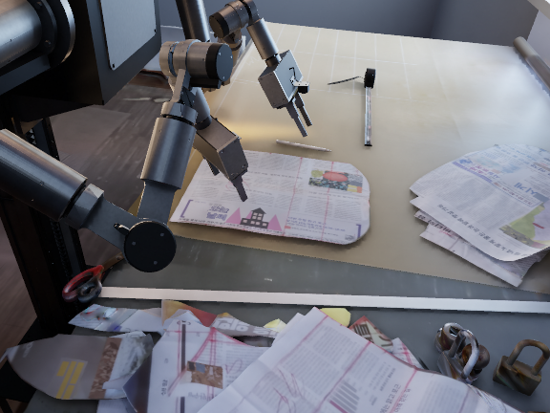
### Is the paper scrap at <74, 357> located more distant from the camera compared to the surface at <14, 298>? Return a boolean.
false

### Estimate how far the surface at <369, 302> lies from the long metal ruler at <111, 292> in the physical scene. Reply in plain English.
A straight line from the long metal ruler at <111, 292> to the surface at <369, 302> would be 44 centimetres long.

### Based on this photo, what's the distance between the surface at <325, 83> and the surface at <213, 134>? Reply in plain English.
The distance from the surface at <325, 83> to the surface at <213, 134> is 86 centimetres.

